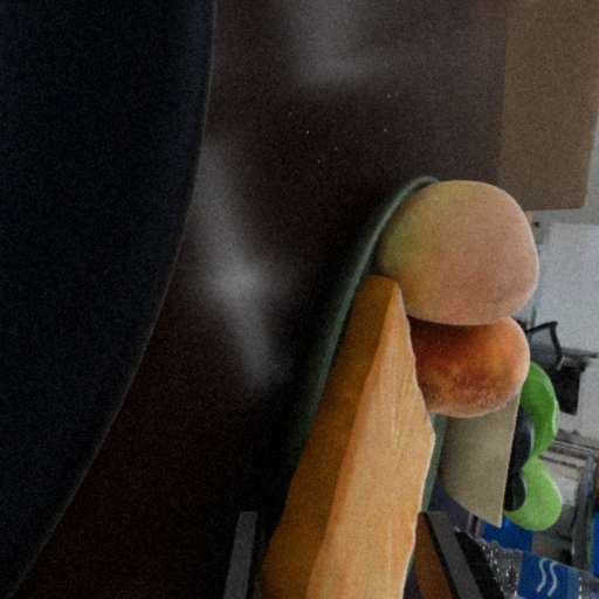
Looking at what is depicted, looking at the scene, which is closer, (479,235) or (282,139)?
(282,139)

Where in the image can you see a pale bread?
(480, 261)

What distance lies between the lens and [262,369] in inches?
5.95

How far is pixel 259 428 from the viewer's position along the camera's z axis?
15.4cm

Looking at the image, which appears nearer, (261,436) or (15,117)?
(15,117)

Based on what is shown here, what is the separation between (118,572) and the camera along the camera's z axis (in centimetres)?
10.7

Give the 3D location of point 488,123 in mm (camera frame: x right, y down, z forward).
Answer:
(187, -175, 475)

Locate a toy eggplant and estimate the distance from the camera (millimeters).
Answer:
(522,458), 390 millimeters

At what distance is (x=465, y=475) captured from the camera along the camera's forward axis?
1.369 feet

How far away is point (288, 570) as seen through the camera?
0.373 ft

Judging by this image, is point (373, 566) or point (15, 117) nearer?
point (15, 117)

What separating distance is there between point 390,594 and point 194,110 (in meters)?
0.193

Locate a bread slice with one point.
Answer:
(358,440)

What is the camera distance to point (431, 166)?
301 mm

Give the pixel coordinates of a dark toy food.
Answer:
[513, 486]

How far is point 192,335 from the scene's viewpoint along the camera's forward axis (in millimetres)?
119

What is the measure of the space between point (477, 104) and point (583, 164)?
603 millimetres

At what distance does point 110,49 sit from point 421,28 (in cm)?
21.9

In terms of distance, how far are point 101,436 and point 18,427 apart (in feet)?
0.046

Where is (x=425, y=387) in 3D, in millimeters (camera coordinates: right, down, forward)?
(62, 44, 236)

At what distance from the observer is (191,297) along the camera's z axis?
0.381 feet
